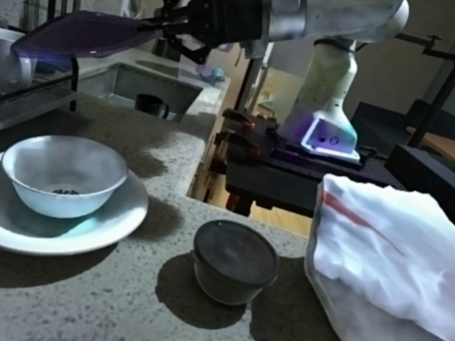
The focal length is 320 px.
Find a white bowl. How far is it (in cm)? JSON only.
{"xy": [59, 169], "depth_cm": 46.2}
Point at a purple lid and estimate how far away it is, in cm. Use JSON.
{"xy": [76, 31], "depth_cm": 41.0}
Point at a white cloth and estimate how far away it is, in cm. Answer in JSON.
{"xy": [381, 241], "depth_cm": 35.7}
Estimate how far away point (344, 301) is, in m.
0.318
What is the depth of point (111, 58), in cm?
139.1
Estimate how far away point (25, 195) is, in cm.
35.9
